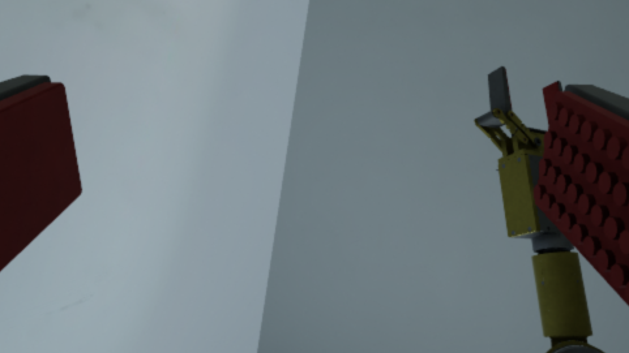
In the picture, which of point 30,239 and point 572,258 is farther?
point 572,258

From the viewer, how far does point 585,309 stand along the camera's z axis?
54.1 cm

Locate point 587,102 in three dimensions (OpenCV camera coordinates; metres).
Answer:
(0.043, -0.012, 0.082)

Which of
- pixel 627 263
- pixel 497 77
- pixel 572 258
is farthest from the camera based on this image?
pixel 497 77

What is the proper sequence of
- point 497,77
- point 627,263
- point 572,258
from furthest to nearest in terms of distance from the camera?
point 497,77, point 572,258, point 627,263

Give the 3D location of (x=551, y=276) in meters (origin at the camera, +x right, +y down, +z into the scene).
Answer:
(0.253, 0.107, 0.552)

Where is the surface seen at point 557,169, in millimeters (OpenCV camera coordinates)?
(41, -1, 87)

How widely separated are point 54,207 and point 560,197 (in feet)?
0.280

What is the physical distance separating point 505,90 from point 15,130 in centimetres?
59.7

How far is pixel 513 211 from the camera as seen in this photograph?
0.578 m

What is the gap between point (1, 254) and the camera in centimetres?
7.3

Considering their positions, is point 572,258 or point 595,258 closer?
point 595,258

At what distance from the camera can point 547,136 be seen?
90 mm

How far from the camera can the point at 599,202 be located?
0.075 m

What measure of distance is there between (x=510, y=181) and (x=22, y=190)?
22.59 inches

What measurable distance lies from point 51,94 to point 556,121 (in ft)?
0.281

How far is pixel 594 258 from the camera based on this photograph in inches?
3.01

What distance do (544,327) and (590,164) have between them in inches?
21.42

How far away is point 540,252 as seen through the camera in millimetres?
595

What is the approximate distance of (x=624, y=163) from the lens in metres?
0.068

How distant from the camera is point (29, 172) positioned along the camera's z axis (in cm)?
7.9

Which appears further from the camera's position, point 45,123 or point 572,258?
point 572,258
